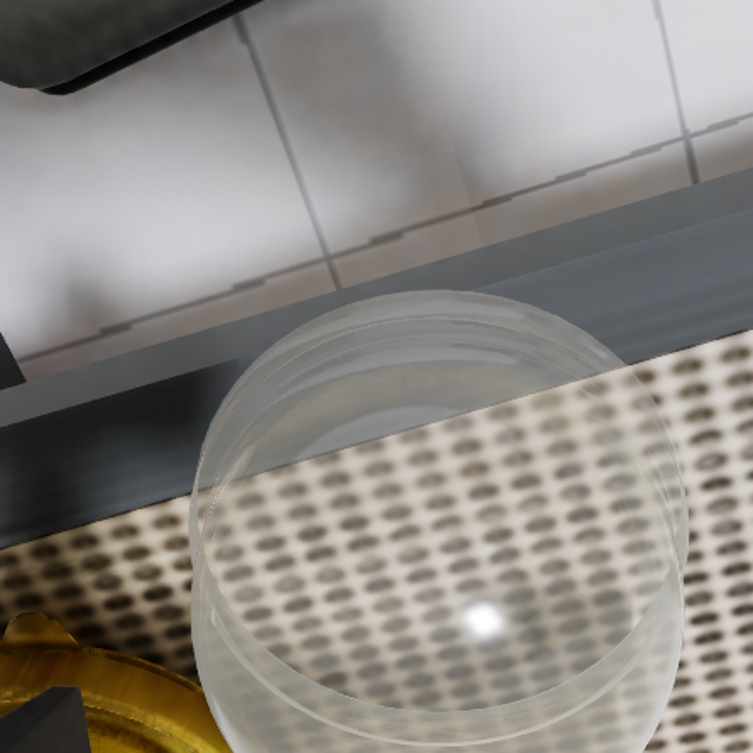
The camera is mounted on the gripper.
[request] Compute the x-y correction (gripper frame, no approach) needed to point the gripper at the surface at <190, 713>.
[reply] Left by 3.9 cm; down by 2.6 cm.
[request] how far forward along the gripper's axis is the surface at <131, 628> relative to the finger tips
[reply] 4.0 cm.
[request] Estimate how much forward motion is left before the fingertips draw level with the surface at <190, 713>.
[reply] 3.3 cm.
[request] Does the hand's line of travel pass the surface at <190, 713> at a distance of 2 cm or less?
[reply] No.
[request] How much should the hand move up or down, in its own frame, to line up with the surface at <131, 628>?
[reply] Down by 1.6 cm.
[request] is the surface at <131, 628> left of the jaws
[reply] Yes.
